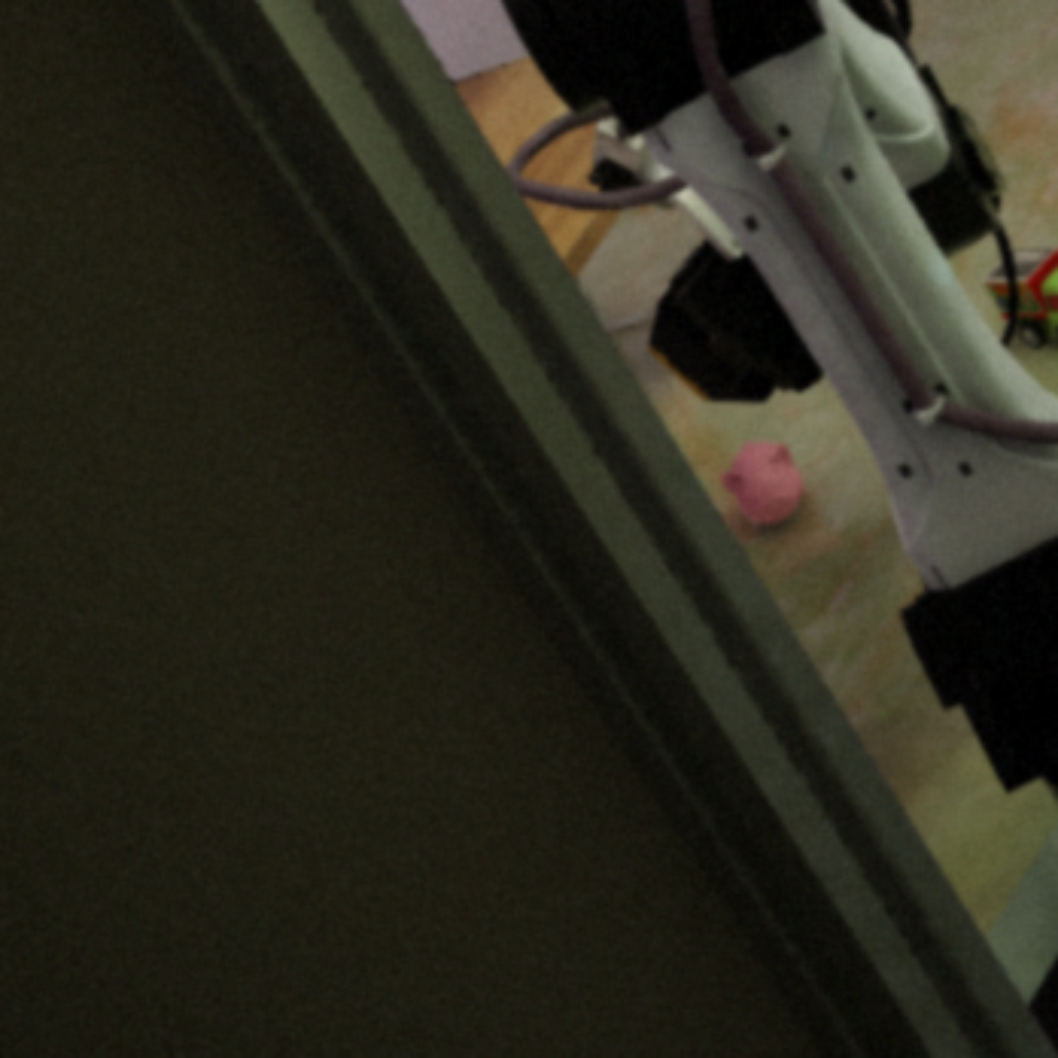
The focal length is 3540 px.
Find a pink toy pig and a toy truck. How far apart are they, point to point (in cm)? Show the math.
Pink toy pig: pixel (770, 484), depth ≈ 157.6 cm
Toy truck: pixel (1050, 293), depth ≈ 157.5 cm
Gap across the image ≈ 15.1 cm
Depth gap = 157.6 - 157.5 = 0.1 cm
Distance = √(gap across the image² + depth gap²) = √(15.1² + 0.1²) = 15.1 cm
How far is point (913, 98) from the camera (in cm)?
122.1
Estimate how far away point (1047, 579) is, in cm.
112.7
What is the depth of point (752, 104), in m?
1.04
